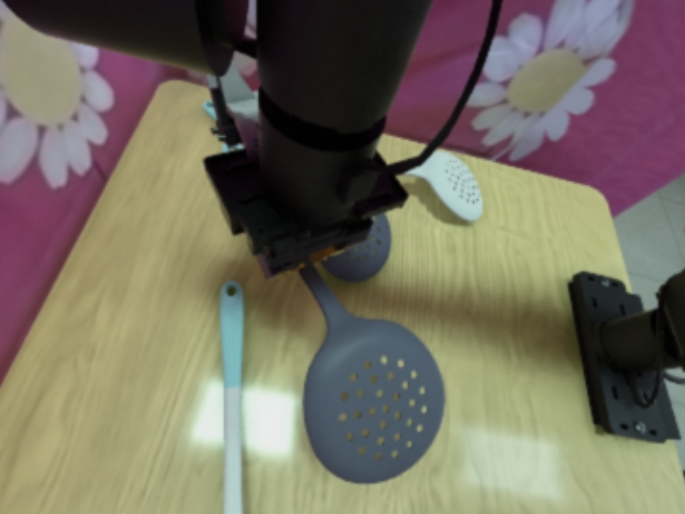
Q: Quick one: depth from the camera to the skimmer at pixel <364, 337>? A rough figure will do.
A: 21 centimeters
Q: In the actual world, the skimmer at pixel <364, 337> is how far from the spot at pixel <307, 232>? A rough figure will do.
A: 9 centimeters
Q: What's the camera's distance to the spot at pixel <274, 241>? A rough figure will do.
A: 16 centimeters
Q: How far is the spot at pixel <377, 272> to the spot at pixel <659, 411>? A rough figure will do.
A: 35 centimeters
